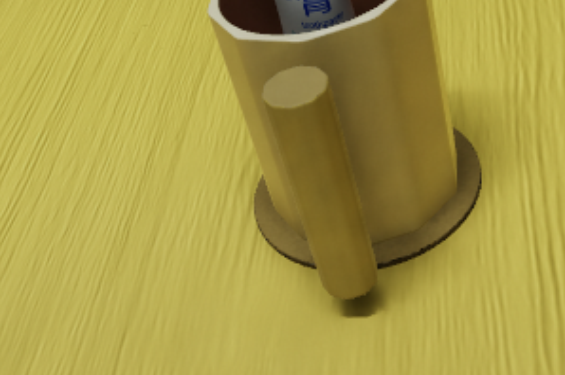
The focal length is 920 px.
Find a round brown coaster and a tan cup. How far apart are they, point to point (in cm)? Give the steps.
Round brown coaster: at (465, 167), depth ~ 39.6 cm
Tan cup: at (336, 148), depth ~ 30.2 cm
Difference across the image ~ 6.4 cm
Depth difference = 39.6 - 30.2 = 9.4 cm
Distance = sqrt(difference across the image**2 + depth difference**2) = sqrt(6.4**2 + 9.4**2) = 11.4 cm
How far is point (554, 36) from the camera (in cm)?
45.2
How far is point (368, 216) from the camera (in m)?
0.37
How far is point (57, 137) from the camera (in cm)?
50.4
